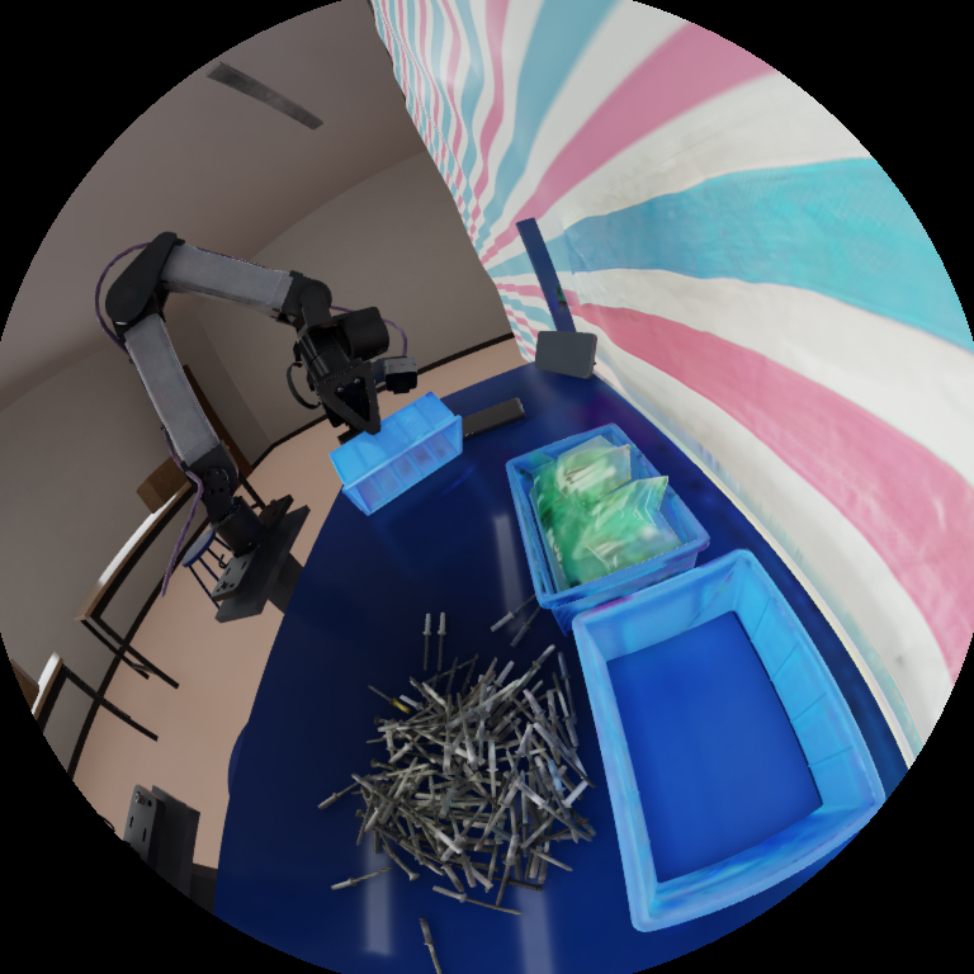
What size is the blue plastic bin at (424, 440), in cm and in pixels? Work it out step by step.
Physical size: about 14.1 cm
Opposite edges: (342, 488), (453, 414)
Size in pixels = sqrt((453 - 342)^2 + (488 - 414)^2) = 133 px
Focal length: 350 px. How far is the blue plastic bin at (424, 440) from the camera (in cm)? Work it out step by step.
Distance from the camera = focal length * physical size / size in pixels = 350 * 14.1 / 133 = 37.1 cm
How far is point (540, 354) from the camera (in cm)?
57.5
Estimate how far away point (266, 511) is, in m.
0.478
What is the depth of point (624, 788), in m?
0.085
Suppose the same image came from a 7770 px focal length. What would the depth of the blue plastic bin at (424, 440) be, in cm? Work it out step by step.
Distance from the camera = focal length * physical size / size in pixels = 7770 * 14.1 / 133 = 823.7 cm
